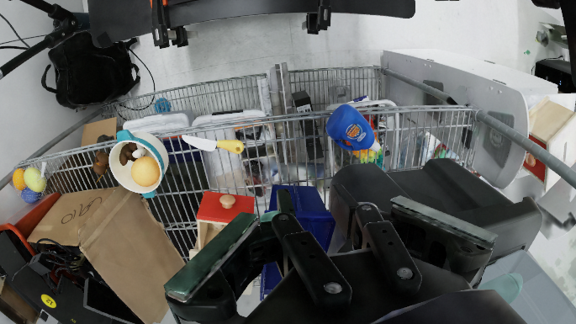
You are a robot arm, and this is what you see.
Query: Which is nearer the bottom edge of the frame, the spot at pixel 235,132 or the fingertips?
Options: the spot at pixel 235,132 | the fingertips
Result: the fingertips
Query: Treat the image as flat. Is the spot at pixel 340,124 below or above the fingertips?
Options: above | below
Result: above
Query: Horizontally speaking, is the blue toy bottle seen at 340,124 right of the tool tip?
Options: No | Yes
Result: Yes
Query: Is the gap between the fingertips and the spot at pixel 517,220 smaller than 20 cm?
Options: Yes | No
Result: No
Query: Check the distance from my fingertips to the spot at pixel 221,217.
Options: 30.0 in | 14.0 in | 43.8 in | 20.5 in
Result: 14.0 in
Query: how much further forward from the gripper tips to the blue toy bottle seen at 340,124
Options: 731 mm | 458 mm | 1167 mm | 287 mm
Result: 287 mm
